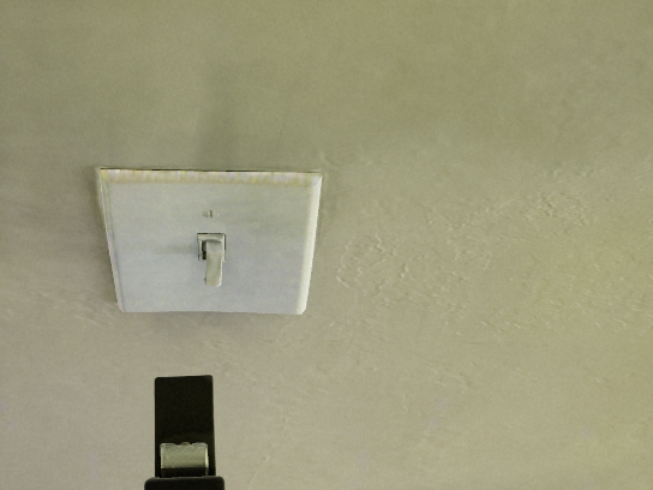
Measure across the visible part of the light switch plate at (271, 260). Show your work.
Real size ≈ 8.0 cm
Edge pixels: (108, 240), (314, 243)
Size in the image = sqrt((314 - 108)^2 + (243 - 240)^2) = 206 px
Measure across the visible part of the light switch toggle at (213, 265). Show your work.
Real size ≈ 1.9 cm
Edge pixels: (213, 241), (213, 287)
Size in the image = 287 - 241 = 46 px
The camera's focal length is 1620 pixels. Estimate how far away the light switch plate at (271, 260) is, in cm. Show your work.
Depth = focal length * real size / size in the image = 1620 * 8.0 / 206 = 62.9 cm
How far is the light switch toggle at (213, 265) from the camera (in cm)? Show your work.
Depth = focal length * real size / size in the image = 1620 * 1.9 / 46 = 66.9 cm
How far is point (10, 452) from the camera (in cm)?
87.6
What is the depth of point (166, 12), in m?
0.49
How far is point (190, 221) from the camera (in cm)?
61.8
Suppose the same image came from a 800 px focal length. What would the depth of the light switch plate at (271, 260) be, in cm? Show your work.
Depth = focal length * real size / size in the image = 800 * 8.0 / 206 = 31.1 cm
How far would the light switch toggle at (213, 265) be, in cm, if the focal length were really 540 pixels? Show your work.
Depth = focal length * real size / size in the image = 540 * 1.9 / 46 = 22.3 cm
